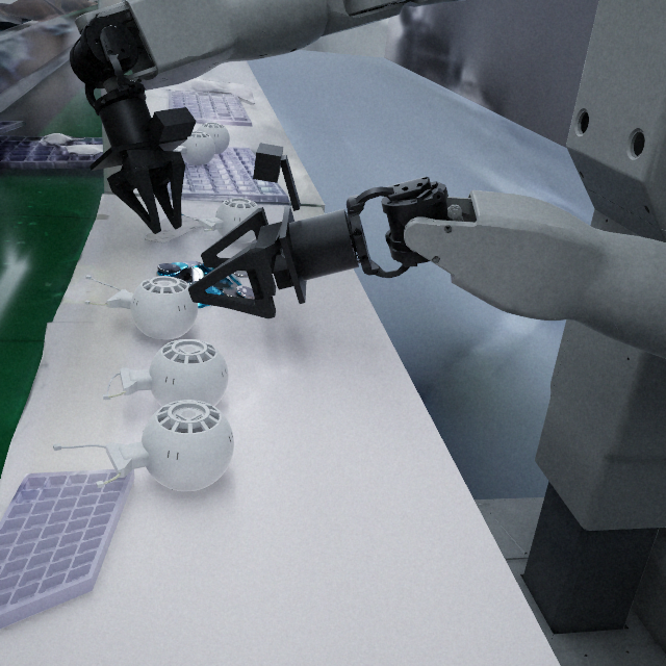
[request] What's the distance from my viewpoint to the white plastic bags at <195, 84>?
[reply] 2202 mm
[request] When you look at this picture and think about how far things are from the camera, which would you say is nearer, the point at <568, 139> or the white housing at <184, 452>?
[reply] The white housing at <184, 452>
[request] depth of the point at <167, 287>
[reply] 724 mm
